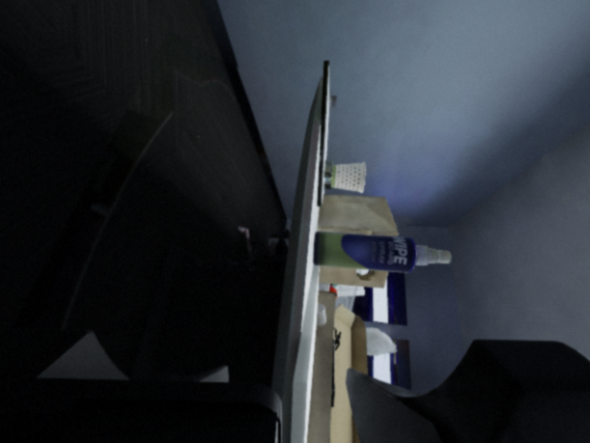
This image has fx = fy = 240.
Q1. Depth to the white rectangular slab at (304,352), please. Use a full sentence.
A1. From the lens, the white rectangular slab at (304,352) is about 18.6 cm away.

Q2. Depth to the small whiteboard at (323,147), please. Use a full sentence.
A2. From the lens, the small whiteboard at (323,147) is about 35.5 cm away.

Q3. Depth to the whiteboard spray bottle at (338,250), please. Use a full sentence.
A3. From the lens, the whiteboard spray bottle at (338,250) is about 33.8 cm away.

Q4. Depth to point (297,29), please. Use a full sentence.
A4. From the lens, point (297,29) is about 151.6 cm away.

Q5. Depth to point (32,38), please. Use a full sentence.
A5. From the lens, point (32,38) is about 63.8 cm away.

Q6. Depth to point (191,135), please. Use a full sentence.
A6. From the lens, point (191,135) is about 140.0 cm away.

